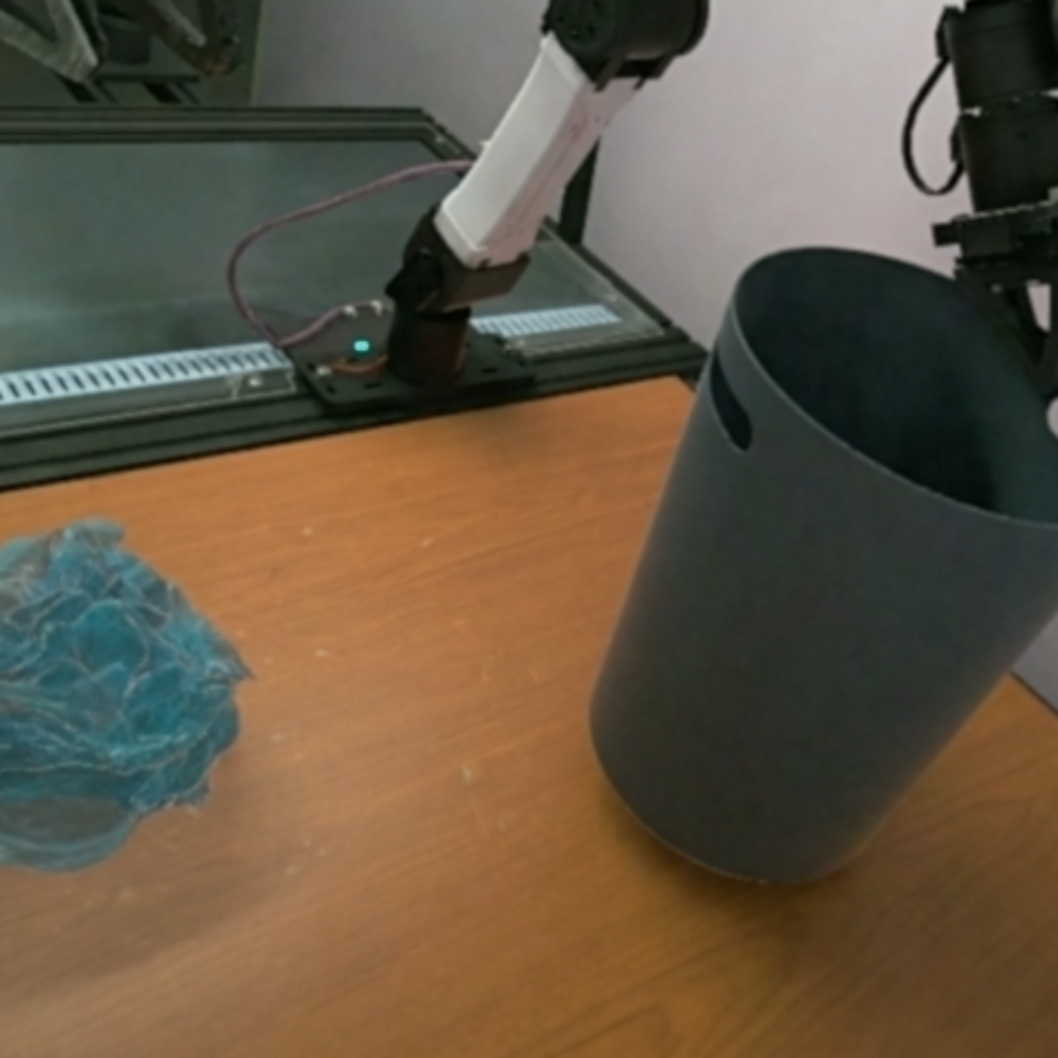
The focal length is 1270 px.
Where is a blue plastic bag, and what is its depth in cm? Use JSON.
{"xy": [50, 643], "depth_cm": 59.1}
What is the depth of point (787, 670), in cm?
60.4
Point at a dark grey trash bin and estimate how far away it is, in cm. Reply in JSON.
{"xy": [895, 576], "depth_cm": 55.5}
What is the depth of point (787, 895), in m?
0.73
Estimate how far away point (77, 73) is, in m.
0.43
